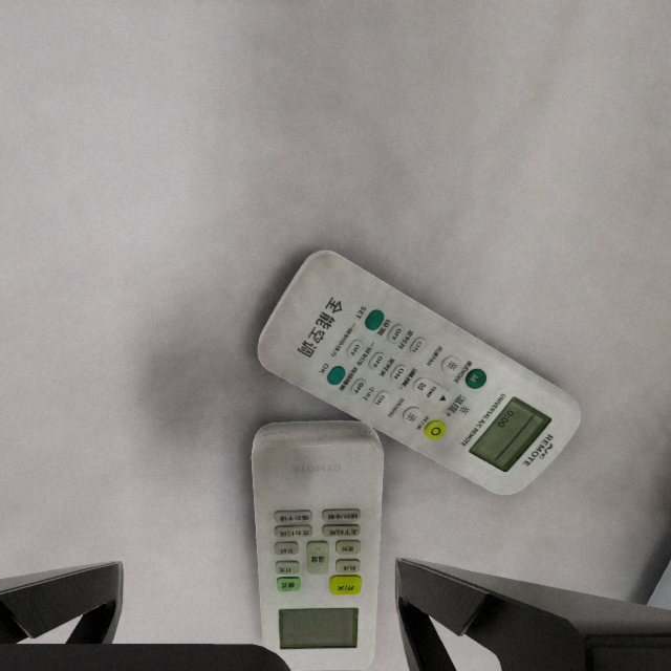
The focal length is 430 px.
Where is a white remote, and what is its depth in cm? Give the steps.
Position in the image: (318, 482)
Edges: (257, 545), (379, 545)
Apparent size = 379 - 257 = 122 px
Physical size ~ 5.3 cm
Distance from the camera = focal length * physical size / apparent size = 430 * 5.3 / 122 = 18.7 cm
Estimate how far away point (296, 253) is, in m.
0.17
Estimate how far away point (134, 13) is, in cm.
14.3
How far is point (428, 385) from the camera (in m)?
0.16
